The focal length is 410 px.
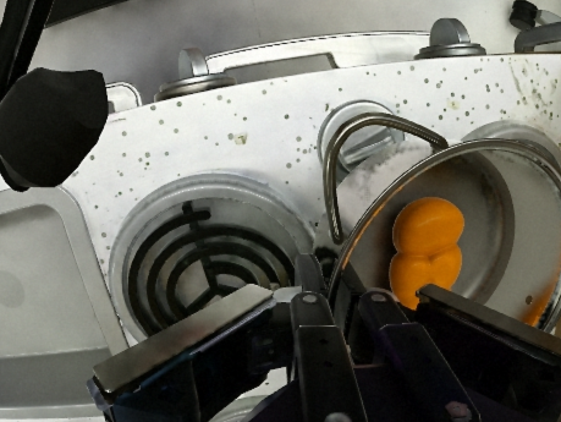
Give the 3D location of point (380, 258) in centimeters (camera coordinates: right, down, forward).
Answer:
(5.3, 2.5, 21.0)

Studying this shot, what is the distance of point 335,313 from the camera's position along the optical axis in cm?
15.4

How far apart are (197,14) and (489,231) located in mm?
683

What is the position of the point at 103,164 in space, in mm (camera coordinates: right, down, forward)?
(-102, -28, 219)

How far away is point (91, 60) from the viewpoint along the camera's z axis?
700 millimetres

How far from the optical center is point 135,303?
225mm

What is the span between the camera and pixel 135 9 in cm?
68.5

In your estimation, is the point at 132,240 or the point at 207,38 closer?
the point at 132,240

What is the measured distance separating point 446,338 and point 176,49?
740mm

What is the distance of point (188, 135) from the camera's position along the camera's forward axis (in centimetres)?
22.1

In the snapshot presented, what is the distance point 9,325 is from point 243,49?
13.10 inches

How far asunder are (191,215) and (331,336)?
0.446 feet

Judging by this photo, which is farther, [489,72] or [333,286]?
[489,72]

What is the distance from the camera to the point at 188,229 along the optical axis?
0.229 meters

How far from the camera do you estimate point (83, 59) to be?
697 millimetres

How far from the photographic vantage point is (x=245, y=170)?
0.230m

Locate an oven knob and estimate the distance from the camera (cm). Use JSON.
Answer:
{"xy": [192, 71], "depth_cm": 24.2}

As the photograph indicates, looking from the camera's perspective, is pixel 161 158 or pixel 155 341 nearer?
pixel 155 341
